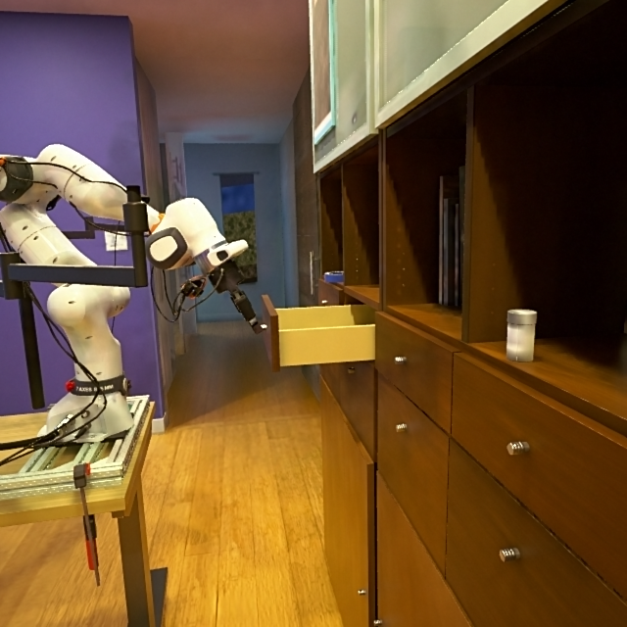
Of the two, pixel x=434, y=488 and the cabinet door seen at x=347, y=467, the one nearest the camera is pixel x=434, y=488.
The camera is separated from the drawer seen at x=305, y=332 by 104 cm.
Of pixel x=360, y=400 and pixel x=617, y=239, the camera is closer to pixel x=617, y=239.
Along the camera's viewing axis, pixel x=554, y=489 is 45 cm out.
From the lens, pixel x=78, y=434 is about 116 cm away.
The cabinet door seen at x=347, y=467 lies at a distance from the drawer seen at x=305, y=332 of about 49 cm.
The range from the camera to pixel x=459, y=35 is 59 cm.
